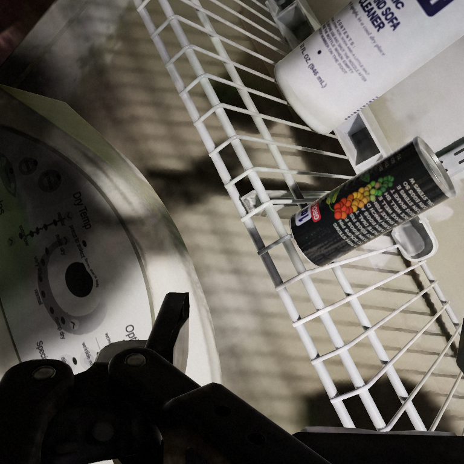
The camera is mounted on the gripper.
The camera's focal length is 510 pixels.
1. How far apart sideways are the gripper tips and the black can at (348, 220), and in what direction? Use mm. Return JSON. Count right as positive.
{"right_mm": 38}
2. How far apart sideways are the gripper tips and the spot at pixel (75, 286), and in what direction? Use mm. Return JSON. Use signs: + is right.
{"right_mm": -171}
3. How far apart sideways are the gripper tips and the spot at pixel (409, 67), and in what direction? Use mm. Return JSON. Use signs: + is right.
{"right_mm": 115}
